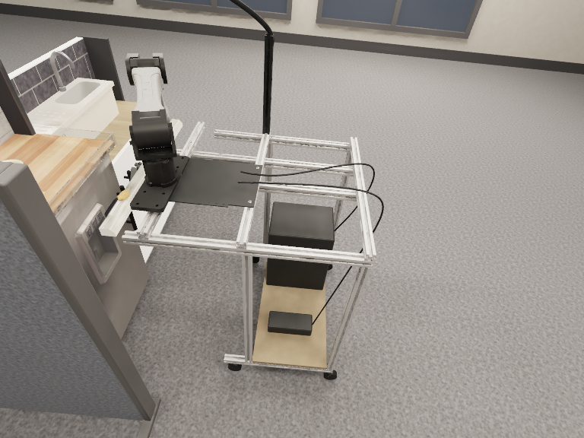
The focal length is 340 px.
Estimate how far from the lens pixel x=323, y=288 is. -> 122.4 cm
Please tell me the depth of pixel x=373, y=366 as seen from the camera. -> 112.0 cm
Determine the additional camera distance of pixel x=295, y=208 over pixel x=148, y=80. -> 34.6 cm
What is the Euclidean distance between pixel x=323, y=288 and pixel x=468, y=410? -> 57.4 cm
Which of pixel x=445, y=318 and pixel x=468, y=410 is at the front, depth-wise? -> pixel x=468, y=410
How far is pixel x=332, y=382 from me, looking through this camera? -> 107.2 cm
